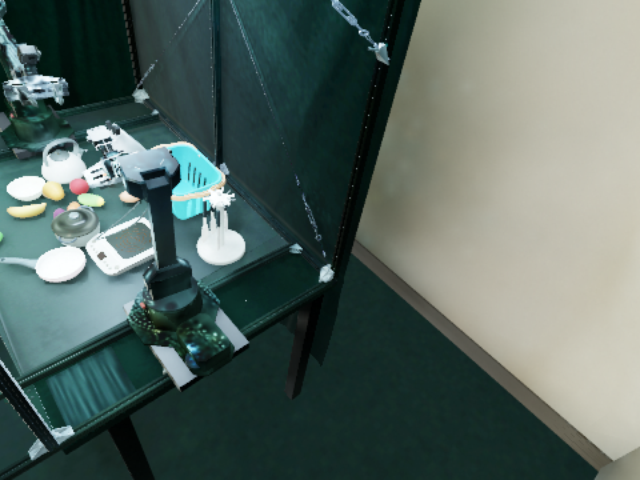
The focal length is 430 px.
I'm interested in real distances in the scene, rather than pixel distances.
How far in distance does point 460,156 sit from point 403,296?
855mm

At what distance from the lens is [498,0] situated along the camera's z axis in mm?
1340

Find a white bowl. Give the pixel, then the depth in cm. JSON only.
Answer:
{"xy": [16, 188], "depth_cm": 134.5}

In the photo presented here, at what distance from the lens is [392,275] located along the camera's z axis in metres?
2.241

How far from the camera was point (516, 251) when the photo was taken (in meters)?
1.642

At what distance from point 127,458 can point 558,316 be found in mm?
1508

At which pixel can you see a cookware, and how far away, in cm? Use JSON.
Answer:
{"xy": [86, 226], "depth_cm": 120.0}

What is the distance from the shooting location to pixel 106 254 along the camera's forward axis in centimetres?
118.5

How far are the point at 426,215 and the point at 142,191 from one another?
138.9 centimetres

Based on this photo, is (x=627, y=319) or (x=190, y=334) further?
(x=627, y=319)

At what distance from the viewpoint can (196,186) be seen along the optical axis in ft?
4.744

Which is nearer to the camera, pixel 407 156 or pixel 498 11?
pixel 498 11

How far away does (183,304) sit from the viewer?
0.997 metres

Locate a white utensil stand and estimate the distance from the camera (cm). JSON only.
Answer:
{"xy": [215, 250], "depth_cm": 127.3}

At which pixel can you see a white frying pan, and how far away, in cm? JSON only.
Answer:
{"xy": [58, 258], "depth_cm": 118.6}

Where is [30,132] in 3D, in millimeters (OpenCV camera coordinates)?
(-956, -354, 1441)

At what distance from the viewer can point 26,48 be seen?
1.175 metres

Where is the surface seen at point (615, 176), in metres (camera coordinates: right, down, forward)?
(0.890, -0.191, 1.286)

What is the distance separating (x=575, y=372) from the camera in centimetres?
165.9

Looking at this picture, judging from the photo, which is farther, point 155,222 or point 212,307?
point 212,307

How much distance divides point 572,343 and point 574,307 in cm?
16.2
